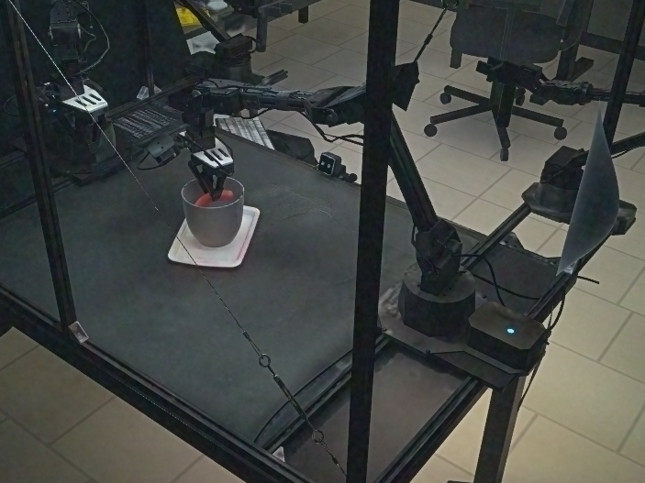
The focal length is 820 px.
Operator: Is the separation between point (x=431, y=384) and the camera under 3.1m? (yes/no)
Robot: Yes
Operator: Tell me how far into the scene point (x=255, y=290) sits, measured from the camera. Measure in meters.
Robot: 1.54m
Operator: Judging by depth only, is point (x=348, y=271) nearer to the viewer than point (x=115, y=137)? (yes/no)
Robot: Yes
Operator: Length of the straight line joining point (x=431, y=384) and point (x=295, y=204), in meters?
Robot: 0.59m
